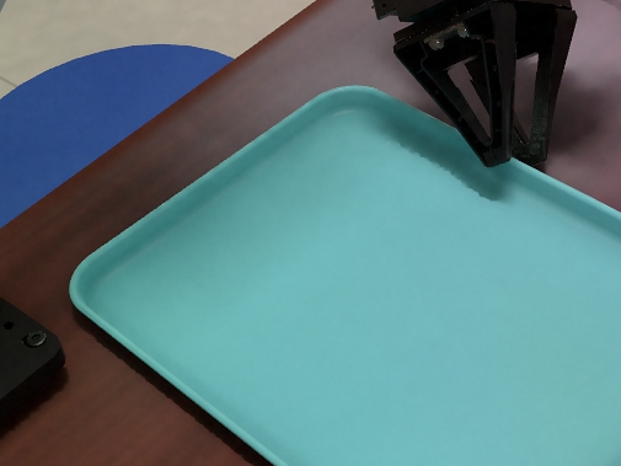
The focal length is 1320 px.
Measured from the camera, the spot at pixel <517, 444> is 0.576 metres away.
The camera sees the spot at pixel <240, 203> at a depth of 0.720 metres.
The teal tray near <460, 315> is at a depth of 0.636 metres.
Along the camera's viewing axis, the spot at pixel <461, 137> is 0.713 metres out.
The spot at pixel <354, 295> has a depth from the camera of 0.656 metres.
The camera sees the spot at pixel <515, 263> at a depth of 0.655 metres.
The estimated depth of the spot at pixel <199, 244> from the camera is 0.701 metres.
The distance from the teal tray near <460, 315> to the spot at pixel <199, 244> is 0.151 metres.
